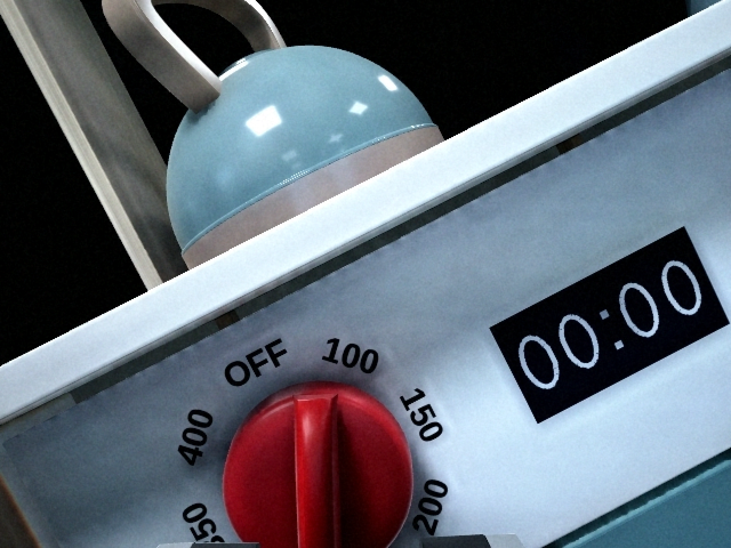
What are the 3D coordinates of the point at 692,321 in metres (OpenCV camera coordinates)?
(0.072, 0.010, 0.117)

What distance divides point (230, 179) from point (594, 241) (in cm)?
12.8

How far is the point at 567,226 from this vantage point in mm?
115

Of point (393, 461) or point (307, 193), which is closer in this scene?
point (393, 461)

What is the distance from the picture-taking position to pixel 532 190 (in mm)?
114

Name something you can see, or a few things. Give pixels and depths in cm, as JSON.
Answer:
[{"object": "red stove knob", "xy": [340, 435], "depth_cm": 10.4}]

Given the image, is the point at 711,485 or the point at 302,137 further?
the point at 302,137

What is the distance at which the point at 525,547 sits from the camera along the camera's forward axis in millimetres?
117

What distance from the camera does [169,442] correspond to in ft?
0.370

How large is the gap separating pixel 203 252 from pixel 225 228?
0.018 metres

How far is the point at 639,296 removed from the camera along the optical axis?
0.116 metres

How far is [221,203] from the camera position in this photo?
19.6 centimetres

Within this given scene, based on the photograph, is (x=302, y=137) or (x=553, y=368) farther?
(x=302, y=137)

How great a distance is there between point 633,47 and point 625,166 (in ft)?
0.092

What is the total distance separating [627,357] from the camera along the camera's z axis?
11.6 cm

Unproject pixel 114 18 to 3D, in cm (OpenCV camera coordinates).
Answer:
(-8.7, -8.8, 18.5)

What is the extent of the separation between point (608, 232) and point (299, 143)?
0.366 ft

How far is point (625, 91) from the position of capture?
0.310 feet
